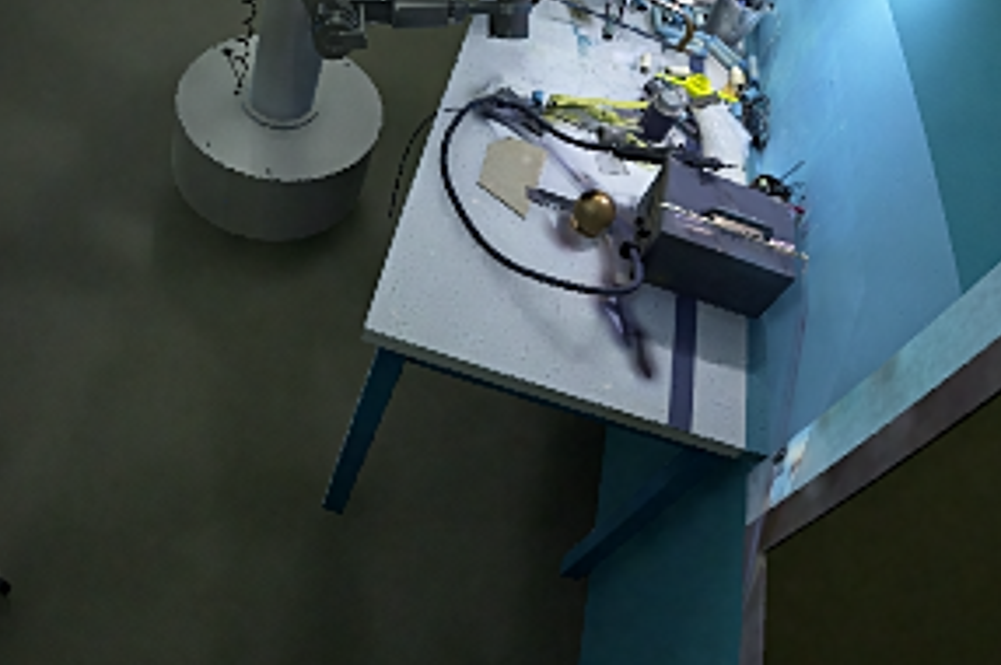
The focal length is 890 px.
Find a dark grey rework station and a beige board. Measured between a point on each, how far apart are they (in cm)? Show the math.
Dark grey rework station: at (757, 285), depth ≈ 141.0 cm
Beige board: at (512, 162), depth ≈ 147.2 cm
Gap in the image plane ≈ 45.1 cm
Depth gap = 147.2 - 141.0 = 6.2 cm
Straight-line distance = √(gap in the image plane² + depth gap²) = √(45.1² + 6.2²) = 45.5 cm
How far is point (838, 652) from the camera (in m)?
0.994
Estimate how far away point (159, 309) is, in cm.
187.9
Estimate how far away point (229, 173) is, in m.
1.848
